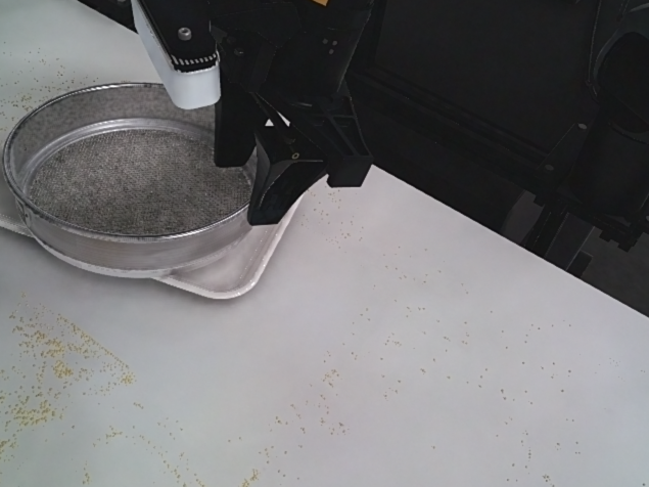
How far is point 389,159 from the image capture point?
105.9cm

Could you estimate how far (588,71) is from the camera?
2.846 ft

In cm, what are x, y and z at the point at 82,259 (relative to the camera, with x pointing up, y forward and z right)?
(-1.2, 50.2, -17.6)

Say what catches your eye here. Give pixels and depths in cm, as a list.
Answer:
- silver sieve [73,117]: 60.6 cm

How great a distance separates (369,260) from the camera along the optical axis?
57.9 centimetres

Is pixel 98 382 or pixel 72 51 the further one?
pixel 72 51

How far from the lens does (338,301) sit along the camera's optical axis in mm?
544

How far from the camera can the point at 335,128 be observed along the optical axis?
356 millimetres

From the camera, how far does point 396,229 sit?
0.609 metres

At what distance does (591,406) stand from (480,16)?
618 millimetres

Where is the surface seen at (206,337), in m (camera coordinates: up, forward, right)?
(-0.069, 0.504, -0.086)

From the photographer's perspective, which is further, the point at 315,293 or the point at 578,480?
the point at 315,293

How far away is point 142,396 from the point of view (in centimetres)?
46.5

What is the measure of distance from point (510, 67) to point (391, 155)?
0.246m

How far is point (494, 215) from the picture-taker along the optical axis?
3.274 feet

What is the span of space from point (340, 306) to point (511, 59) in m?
0.495

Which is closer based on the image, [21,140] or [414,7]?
[21,140]

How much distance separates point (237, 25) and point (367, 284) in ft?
0.920
